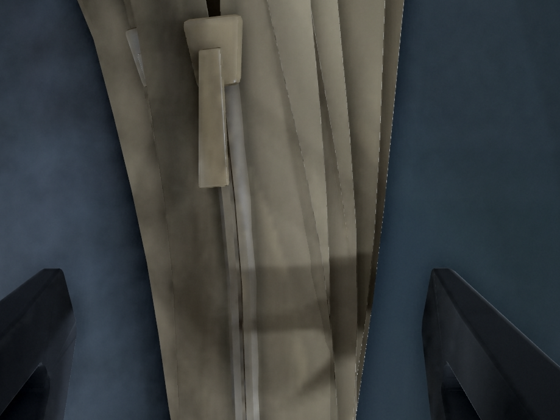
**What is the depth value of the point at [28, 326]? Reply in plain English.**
From the viewpoint of this photo, the point at [28, 326] is 94 mm away.

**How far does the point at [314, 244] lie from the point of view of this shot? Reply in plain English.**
The range from the camera to the point at [314, 244] is 108 mm.

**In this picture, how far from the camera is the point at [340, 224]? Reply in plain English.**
The z-distance from the camera to the point at [340, 224] is 111 mm.

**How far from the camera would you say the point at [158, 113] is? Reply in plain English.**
In camera coordinates, the point at [158, 113] has a depth of 104 mm.

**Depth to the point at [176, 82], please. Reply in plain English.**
The camera is separated from the point at [176, 82] by 101 mm.

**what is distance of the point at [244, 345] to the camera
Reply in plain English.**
The depth of the point at [244, 345] is 108 mm.

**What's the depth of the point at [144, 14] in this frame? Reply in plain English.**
The camera's distance to the point at [144, 14] comes out to 100 mm.

